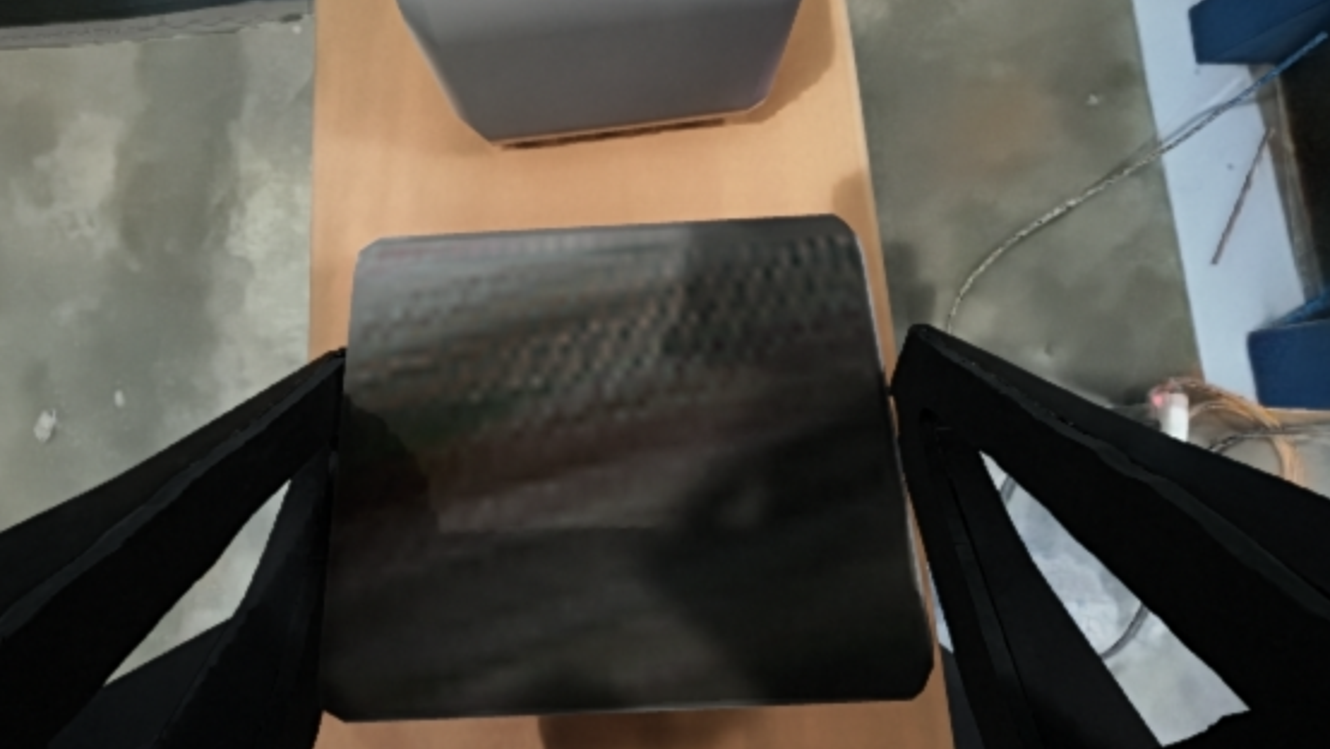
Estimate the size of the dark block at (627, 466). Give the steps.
Actual size ≈ 7.7 cm
Endpoints: (336, 479), (900, 455)
Apparent size = √((900 − 336)² + (479 − 455)²) = 565 px
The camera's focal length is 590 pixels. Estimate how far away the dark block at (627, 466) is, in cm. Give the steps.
Depth = focal length × actual size ÷ apparent size = 590 × 7.7 ÷ 565 = 8.0 cm
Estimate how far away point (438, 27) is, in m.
0.097
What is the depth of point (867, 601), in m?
0.075
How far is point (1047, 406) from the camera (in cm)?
6.7
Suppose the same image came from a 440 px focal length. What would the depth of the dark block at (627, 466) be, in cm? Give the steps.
Depth = focal length × actual size ÷ apparent size = 440 × 7.7 ÷ 565 = 6.0 cm
